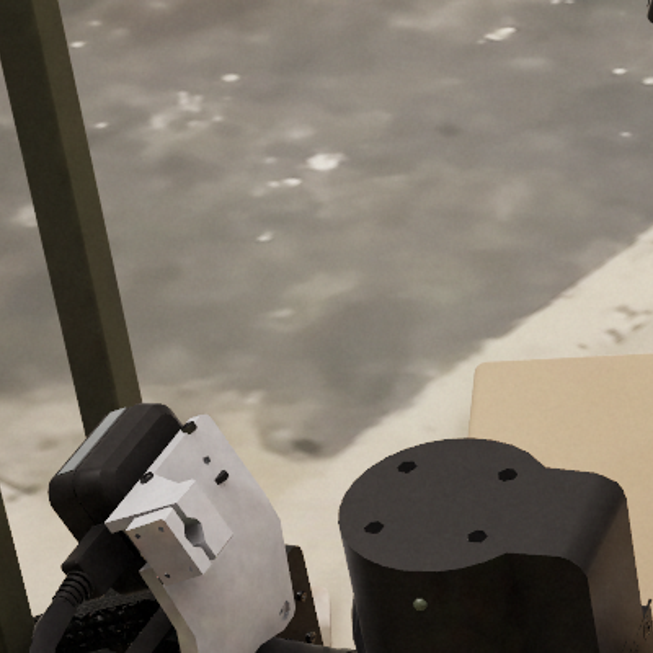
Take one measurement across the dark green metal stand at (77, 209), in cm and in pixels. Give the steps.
Physical size: about 2.4 cm
Edge pixels: (36, 219), (101, 204)
Apparent size = sqrt((101 - 36)^2 + (219 - 204)^2) = 67 px
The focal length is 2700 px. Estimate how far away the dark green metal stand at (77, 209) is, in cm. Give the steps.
Distance = focal length * physical size / apparent size = 2700 * 2.4 / 67 = 96.7 cm
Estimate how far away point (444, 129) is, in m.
1.416
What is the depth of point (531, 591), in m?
0.681
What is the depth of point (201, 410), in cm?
122.5
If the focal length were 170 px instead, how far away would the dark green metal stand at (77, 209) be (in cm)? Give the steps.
Distance = focal length * physical size / apparent size = 170 * 2.4 / 67 = 6.1 cm
